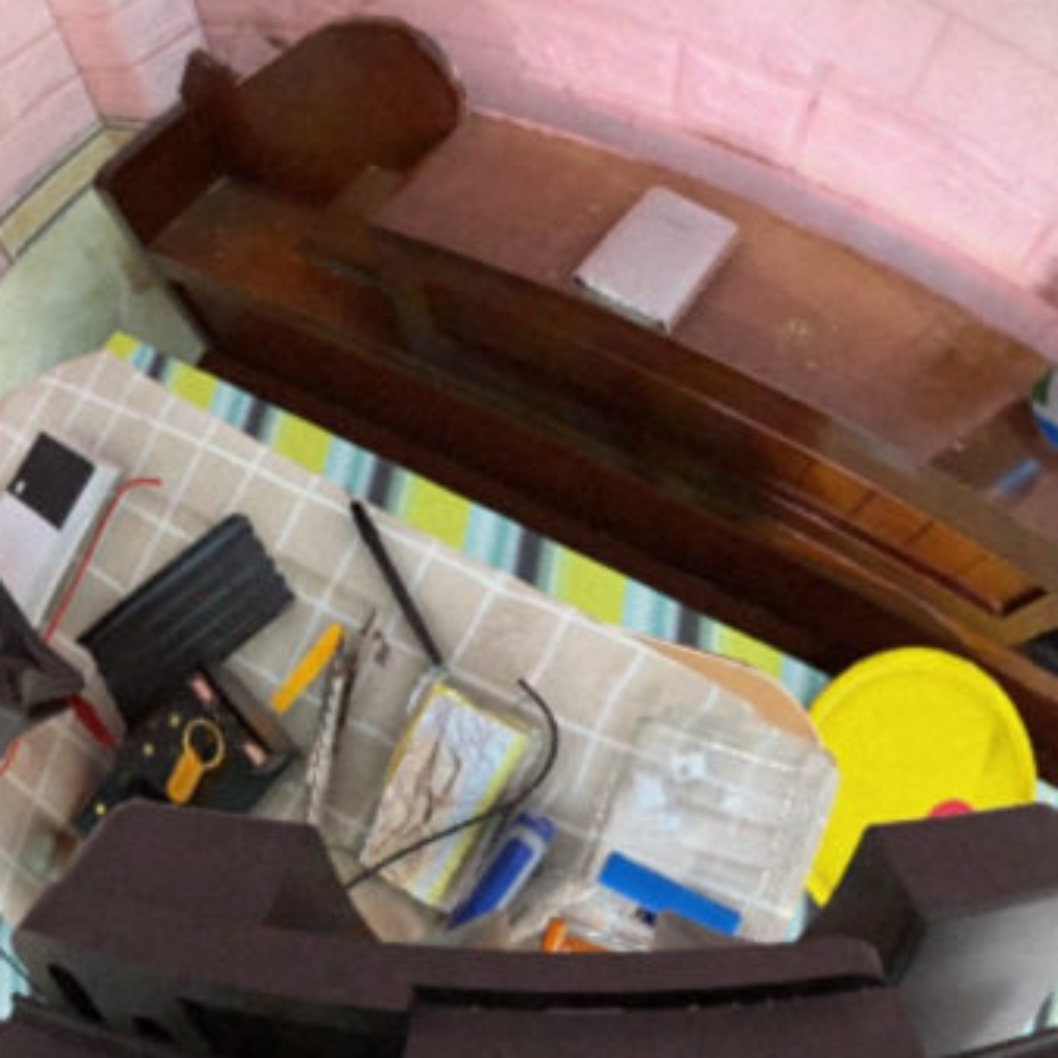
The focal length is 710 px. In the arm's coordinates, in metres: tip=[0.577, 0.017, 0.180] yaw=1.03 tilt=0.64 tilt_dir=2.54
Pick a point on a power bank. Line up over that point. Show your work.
Power bank: at (649, 245)
Where the gripper would land: (560, 833)
Gap right in the image ≈ 0.048 m
Gap up in the image ≈ 0.325 m
Image right, in the arm's axes = (cos(yaw), sin(yaw)) = (cos(1.03), sin(1.03)) = (0.515, 0.857)
Image up, in the arm's axes = (-sin(yaw), cos(yaw)) = (-0.857, 0.515)
Move = gap right × image right + gap up × image up = 0.048 × (0.515, 0.857) + 0.325 × (-0.857, 0.515) = (-0.254, 0.209) m
Target = tip + move = (0.577, 0.017) + (-0.254, 0.209) = (0.323, 0.226) m
Length of the move = √((-0.254)² + 0.209²) = 0.329 m
Lined up before the move (within 0.02 m)? 0.329 ≥ 0.02, so no
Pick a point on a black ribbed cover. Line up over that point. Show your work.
Black ribbed cover: at (158, 636)
Where the gripper would land: (560, 833)
Gap right in the image ≈ -0.222 m
Gap up in the image ≈ 0.090 m
Image right, in the arm's axes = (cos(yaw), sin(yaw)) = (cos(1.03), sin(1.03)) = (0.515, 0.857)
Image up, in the arm's axes = (-sin(yaw), cos(yaw)) = (-0.857, 0.515)
Move = gap right × image right + gap up × image up = -0.222 × (0.515, 0.857) + 0.090 × (-0.857, 0.515) = (-0.191, -0.144) m
Target = tip + move = (0.577, 0.017) + (-0.191, -0.144) = (0.386, -0.127) m
Length of the move = √((-0.191)² + (-0.144)²) = 0.239 m
Lined up before the move (within 0.02 m)? 0.239 ≥ 0.02, so no
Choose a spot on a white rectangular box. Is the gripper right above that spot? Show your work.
White rectangular box: at (57, 480)
Where the gripper would land: (560, 833)
Gap right in the image ≈ -0.298 m
Gap up in the image ≈ 0.174 m
Image right, in the arm's axes = (cos(yaw), sin(yaw)) = (cos(1.03), sin(1.03)) = (0.515, 0.857)
Image up, in the arm's axes = (-sin(yaw), cos(yaw)) = (-0.857, 0.515)
Move = gap right × image right + gap up × image up = -0.298 × (0.515, 0.857) + 0.174 × (-0.857, 0.515) = (-0.303, -0.166) m
Target = tip + move = (0.577, 0.017) + (-0.303, -0.166) = (0.274, -0.149) m
Length of the move = √((-0.303)² + (-0.166)²) = 0.345 m
Lined up (within 0.02 m)? 0.345 ≥ 0.02, so no
